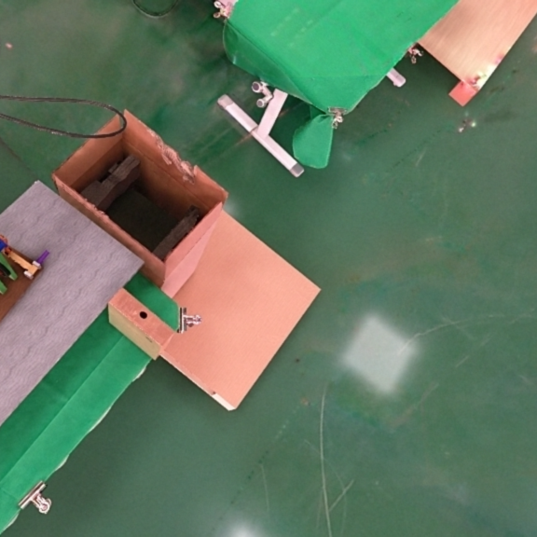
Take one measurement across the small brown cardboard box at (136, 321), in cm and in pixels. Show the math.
Physical size ~ 19.5 cm
Endpoints: (110, 300), (166, 346)
Size in the image = sqrt((166 - 110)**2 + (346 - 300)**2) = 72 px
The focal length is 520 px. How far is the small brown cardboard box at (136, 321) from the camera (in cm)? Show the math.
Distance = focal length * physical size / size in the image = 520 * 19.5 / 72 = 140.8 cm
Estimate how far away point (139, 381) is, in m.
2.140
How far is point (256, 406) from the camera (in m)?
2.232
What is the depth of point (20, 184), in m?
2.268
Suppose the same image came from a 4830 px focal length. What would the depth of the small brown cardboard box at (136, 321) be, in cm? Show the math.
Distance = focal length * physical size / size in the image = 4830 * 19.5 / 72 = 1308.1 cm
